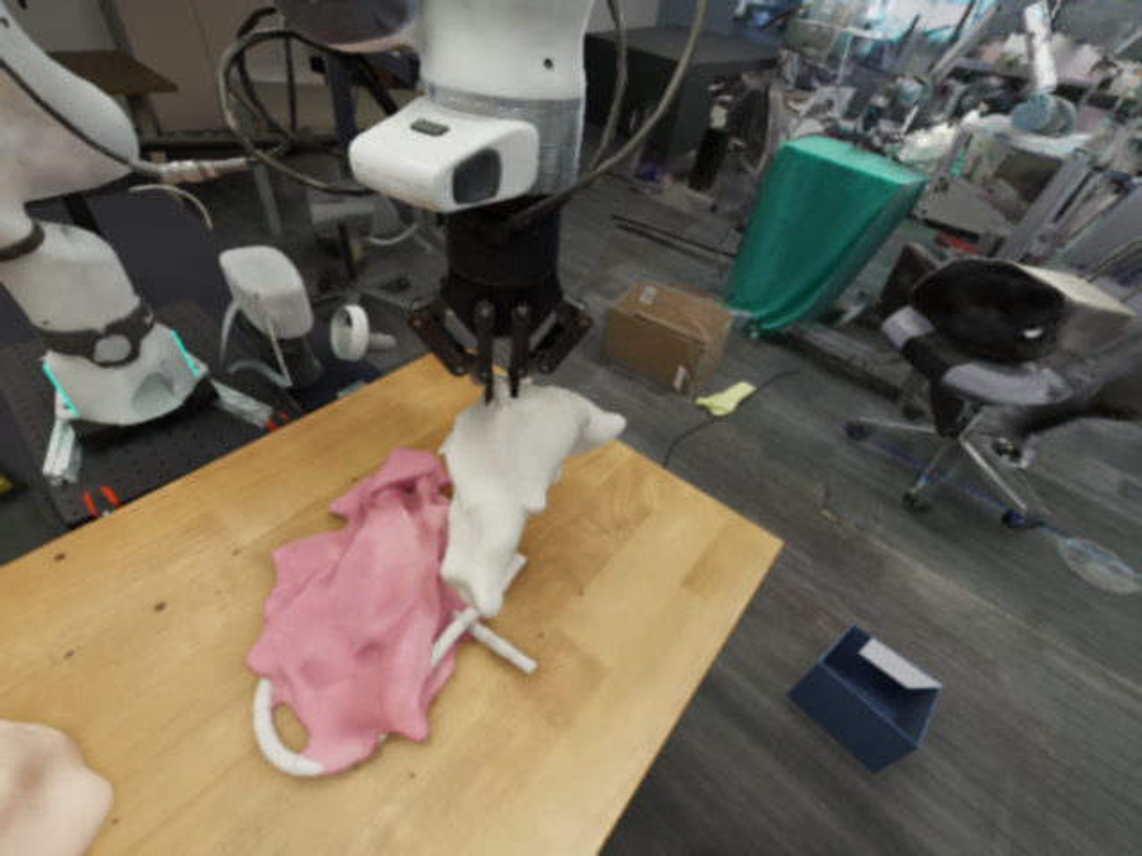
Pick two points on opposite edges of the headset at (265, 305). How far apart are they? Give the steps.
True size ≈ 19.3 cm
Edge pixels: (265, 246), (267, 376)
Size in pixels = sqrt((267 - 265)^2 + (376 - 246)^2) = 130 px
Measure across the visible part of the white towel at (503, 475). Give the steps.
True size ≈ 17.4 cm
Edge pixels: (440, 569), (563, 389)
Size in pixels = sqrt((563 - 440)^2 + (569 - 389)^2) = 218 px
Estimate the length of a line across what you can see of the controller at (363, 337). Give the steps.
True size ≈ 7.0 cm
Edge pixels: (363, 310), (363, 354)
Size in pixels = 354 - 310 = 44 px
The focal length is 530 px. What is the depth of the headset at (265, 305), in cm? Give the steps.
Depth = focal length * true size / size in pixels = 530 * 19.3 / 130 = 78.7 cm
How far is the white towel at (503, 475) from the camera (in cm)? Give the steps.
Depth = focal length * true size / size in pixels = 530 * 17.4 / 218 = 42.3 cm
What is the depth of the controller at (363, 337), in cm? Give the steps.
Depth = focal length * true size / size in pixels = 530 * 7.0 / 44 = 84.3 cm
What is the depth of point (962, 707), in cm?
142.9
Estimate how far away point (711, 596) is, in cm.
58.6
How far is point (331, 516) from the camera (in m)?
0.61
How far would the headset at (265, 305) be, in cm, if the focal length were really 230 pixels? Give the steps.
Depth = focal length * true size / size in pixels = 230 * 19.3 / 130 = 34.1 cm
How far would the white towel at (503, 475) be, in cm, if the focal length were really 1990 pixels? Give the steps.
Depth = focal length * true size / size in pixels = 1990 * 17.4 / 218 = 158.8 cm
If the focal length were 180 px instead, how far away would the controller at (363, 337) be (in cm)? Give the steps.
Depth = focal length * true size / size in pixels = 180 * 7.0 / 44 = 28.6 cm
